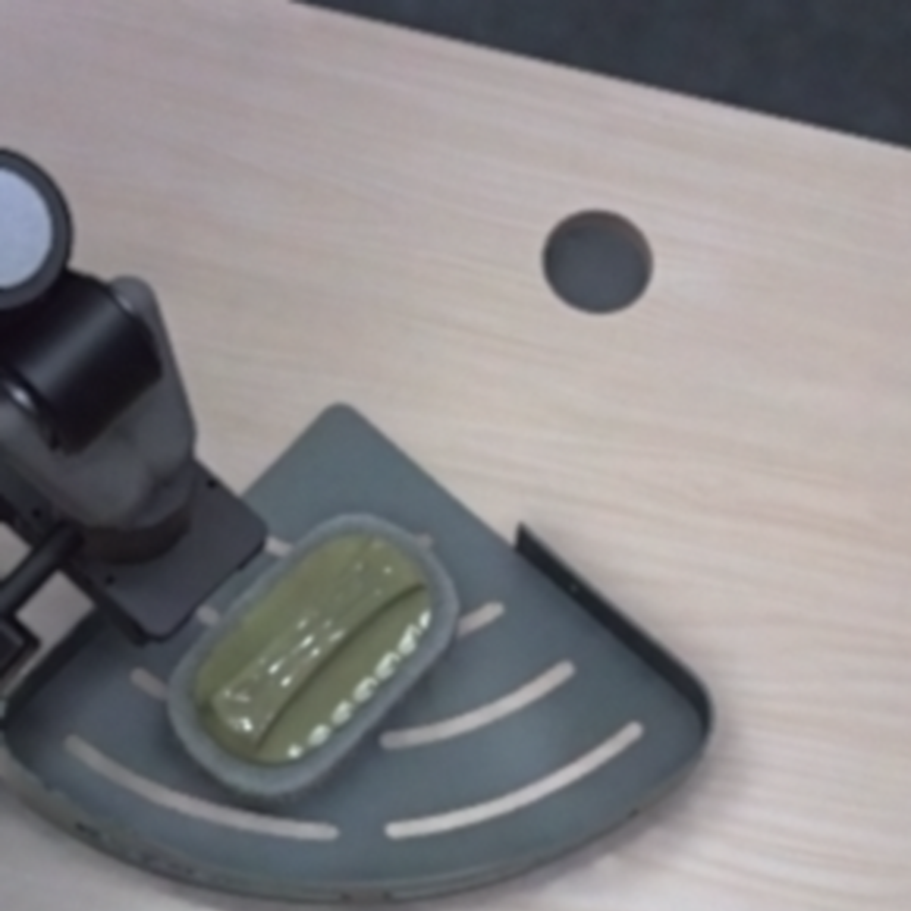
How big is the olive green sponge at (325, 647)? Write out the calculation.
Physical span ≈ 13.9 cm
Endpoints: (198, 775), (427, 546)
Span in pixels = sqrt((427 - 198)^2 + (775 - 546)^2) = 324 px
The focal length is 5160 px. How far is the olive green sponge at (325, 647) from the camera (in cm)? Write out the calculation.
Depth = focal length * physical span / span in pixels = 5160 * 13.9 / 324 = 221.4 cm
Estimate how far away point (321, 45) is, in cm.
226.0
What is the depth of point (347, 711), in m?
2.16
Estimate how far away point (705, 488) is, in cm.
224.1
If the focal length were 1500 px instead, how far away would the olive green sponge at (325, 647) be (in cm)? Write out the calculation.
Depth = focal length * physical span / span in pixels = 1500 * 13.9 / 324 = 64.4 cm
